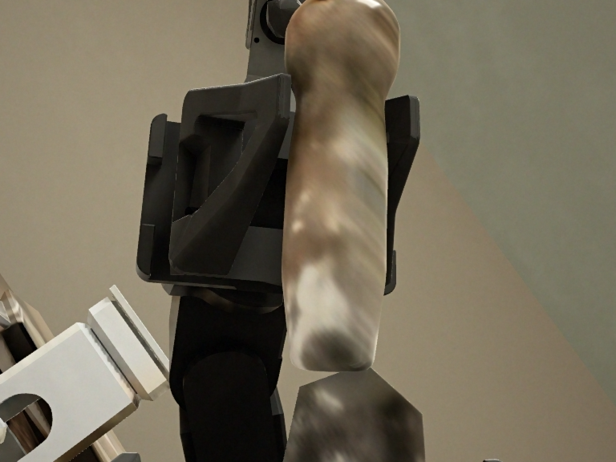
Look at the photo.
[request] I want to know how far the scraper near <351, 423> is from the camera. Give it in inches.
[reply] 6.8 inches
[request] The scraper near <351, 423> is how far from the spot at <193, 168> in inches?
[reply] 4.2 inches
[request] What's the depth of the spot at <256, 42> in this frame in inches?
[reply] 11.2 inches
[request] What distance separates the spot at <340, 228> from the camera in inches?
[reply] 6.3 inches
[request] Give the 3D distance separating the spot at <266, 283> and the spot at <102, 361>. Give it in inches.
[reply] 16.5 inches
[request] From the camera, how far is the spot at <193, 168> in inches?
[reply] 9.0 inches
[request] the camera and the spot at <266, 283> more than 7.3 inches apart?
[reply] yes
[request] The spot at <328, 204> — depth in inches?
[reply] 6.4 inches
